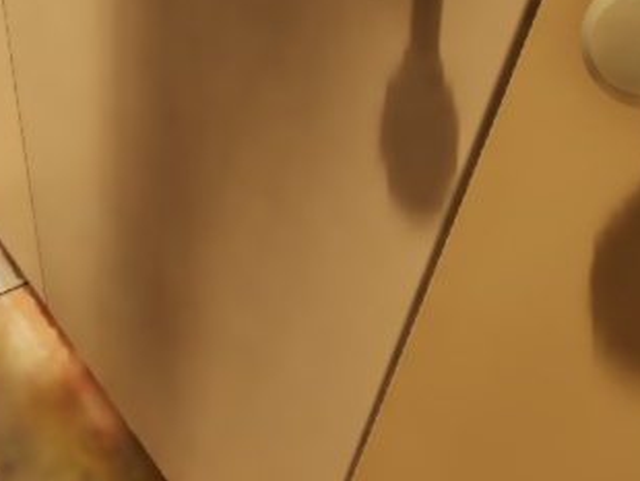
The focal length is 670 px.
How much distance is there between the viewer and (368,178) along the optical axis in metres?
0.265

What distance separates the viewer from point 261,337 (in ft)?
1.220

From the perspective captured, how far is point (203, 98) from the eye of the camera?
0.325 metres

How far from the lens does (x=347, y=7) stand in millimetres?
239

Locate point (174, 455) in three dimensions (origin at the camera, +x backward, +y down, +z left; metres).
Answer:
(-0.557, 0.181, 0.125)

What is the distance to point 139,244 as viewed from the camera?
45.1 centimetres

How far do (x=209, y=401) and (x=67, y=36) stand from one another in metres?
0.265

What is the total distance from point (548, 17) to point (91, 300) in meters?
0.480

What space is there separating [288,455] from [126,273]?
0.599ft

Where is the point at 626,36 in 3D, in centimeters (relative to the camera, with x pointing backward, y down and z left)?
(-15.5, -4.2, -6.0)

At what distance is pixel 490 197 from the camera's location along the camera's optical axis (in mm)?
229

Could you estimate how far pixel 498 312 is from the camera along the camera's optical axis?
0.245 m

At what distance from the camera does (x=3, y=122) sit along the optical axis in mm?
590

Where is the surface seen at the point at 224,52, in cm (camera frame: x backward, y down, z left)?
(-29.9, -8.5, 4.5)

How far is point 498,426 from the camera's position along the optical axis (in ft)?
0.874
